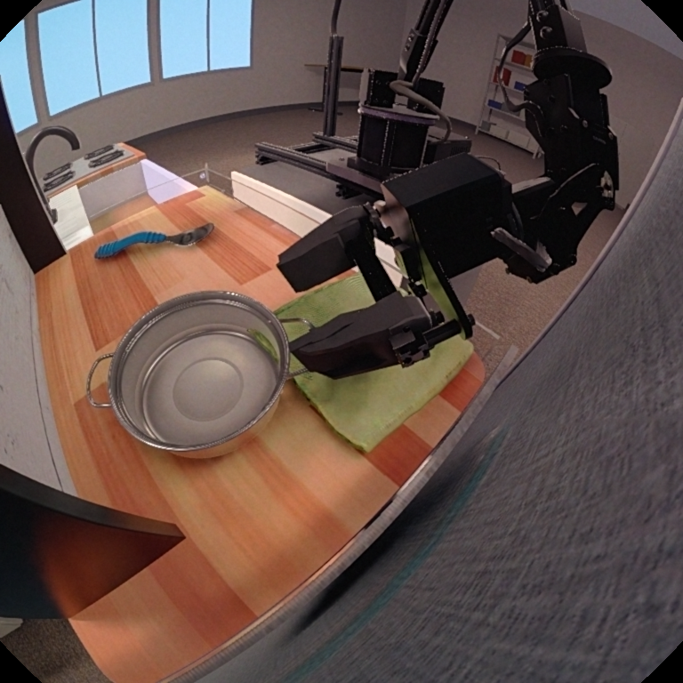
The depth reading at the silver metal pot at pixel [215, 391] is 16.4 cm.
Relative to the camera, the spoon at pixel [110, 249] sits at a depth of 23.3 cm.
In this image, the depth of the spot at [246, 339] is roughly 18.8 cm.
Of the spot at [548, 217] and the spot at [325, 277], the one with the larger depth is the spot at [325, 277].
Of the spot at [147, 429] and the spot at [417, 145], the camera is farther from the spot at [417, 145].
